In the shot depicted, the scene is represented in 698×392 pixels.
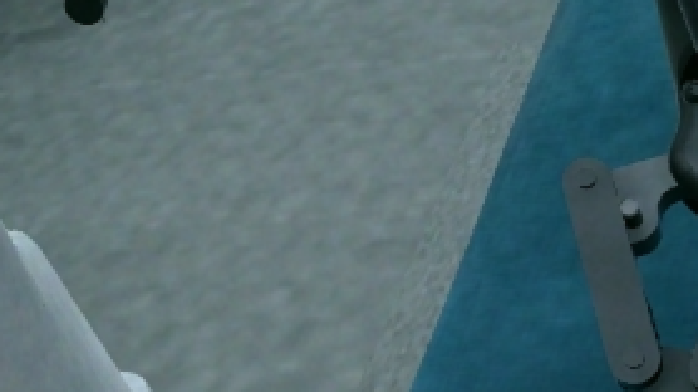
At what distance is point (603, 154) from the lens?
0.624 m

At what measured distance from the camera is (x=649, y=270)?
566 millimetres

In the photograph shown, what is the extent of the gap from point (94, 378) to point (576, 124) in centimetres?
23.8

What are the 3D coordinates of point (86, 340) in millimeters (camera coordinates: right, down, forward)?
(-71, 39, 489)

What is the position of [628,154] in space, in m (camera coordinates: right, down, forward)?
(0.097, -0.014, 0.620)

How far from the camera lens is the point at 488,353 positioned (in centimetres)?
55.7

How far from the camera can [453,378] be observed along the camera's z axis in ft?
1.811

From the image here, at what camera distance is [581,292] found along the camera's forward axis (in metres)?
0.567

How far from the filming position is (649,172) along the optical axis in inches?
17.31

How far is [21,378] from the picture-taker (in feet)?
1.410

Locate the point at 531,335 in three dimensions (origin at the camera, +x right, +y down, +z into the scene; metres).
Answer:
(0.056, 0.043, 0.557)

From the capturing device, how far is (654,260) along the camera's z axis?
0.569m

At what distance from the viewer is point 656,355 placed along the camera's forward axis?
0.412 m
